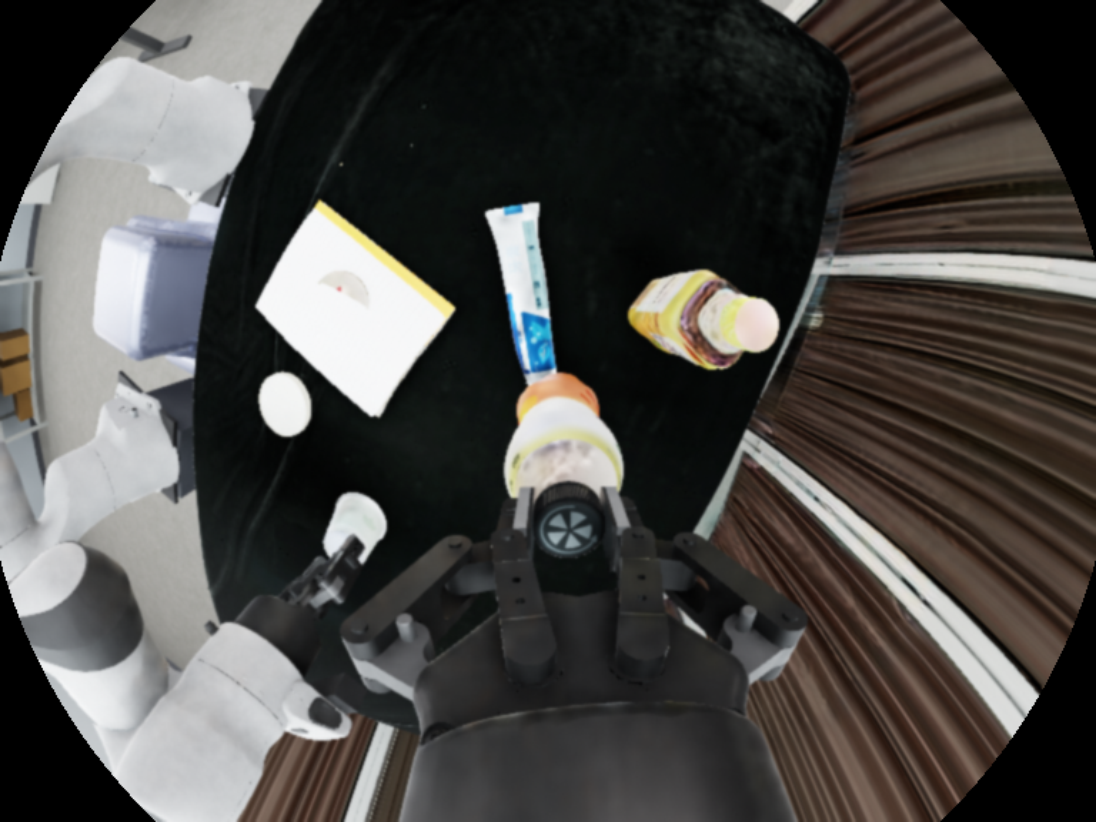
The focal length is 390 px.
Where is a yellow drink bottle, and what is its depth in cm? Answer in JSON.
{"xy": [664, 317], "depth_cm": 25.6}
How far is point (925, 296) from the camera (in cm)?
45.7
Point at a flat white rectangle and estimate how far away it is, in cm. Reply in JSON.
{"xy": [348, 361], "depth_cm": 37.4}
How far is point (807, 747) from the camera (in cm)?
38.1
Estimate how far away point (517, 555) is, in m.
0.123
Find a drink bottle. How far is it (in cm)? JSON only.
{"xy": [572, 443], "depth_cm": 18.9}
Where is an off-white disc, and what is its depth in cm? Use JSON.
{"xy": [278, 398], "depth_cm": 39.3}
